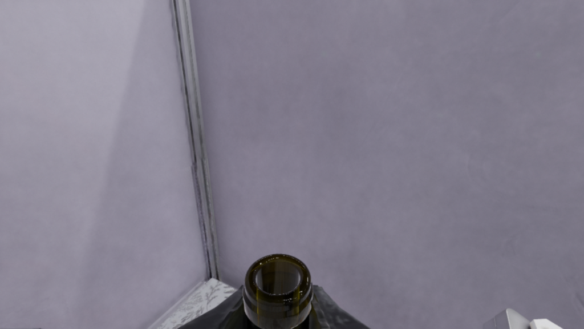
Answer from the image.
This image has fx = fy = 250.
What is the direct line distance between the spot at pixel (183, 36) and the dark wine bottle at pixel (276, 296)?
(1) 1151 millimetres
(2) 615 millimetres
Answer:
2
What is the direct line distance between the spot at pixel (420, 144) and the spot at pixel (338, 245)?
(1) 603 millimetres
(2) 414 millimetres
(3) 284 millimetres
Answer:
3
What is the direct line distance between the spot at pixel (339, 23) and the spot at pixel (333, 144)?
(1) 214 millimetres
(2) 102 millimetres
Answer:
1
What is the direct line distance between the spot at pixel (305, 101) and the spot at pixel (413, 260)?
(1) 96 millimetres
(2) 191 millimetres
(3) 380 millimetres
Answer:
3
